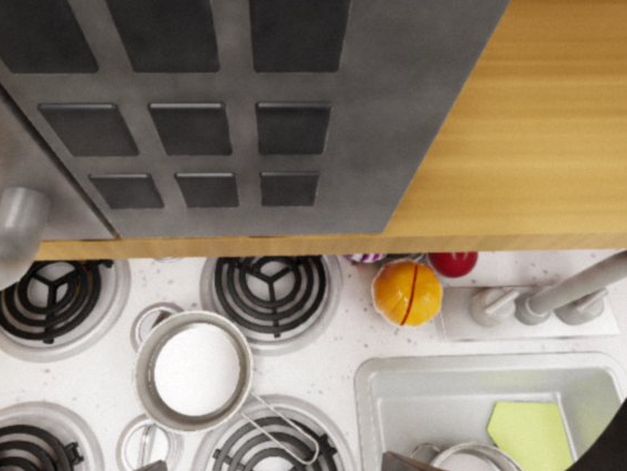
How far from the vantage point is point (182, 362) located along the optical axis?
0.37 metres

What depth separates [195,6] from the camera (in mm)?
55

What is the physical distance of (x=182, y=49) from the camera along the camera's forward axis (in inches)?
2.40

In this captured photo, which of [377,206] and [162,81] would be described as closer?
[162,81]

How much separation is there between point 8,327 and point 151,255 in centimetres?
32.2

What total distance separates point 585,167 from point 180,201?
13.2 centimetres

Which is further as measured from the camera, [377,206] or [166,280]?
[166,280]

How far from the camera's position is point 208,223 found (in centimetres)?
11.4

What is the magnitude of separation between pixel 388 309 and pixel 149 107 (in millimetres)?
332

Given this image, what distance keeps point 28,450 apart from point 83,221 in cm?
31.9

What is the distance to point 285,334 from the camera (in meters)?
0.39

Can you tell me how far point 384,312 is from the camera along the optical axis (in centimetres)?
38.4

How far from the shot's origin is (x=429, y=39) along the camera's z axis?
65mm

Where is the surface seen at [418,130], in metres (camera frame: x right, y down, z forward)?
(0.020, -0.021, 0.084)

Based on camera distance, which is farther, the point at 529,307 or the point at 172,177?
the point at 529,307

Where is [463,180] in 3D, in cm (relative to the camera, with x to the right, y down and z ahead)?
(4.9, -1.8, 14.1)

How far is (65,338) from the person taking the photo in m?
0.37
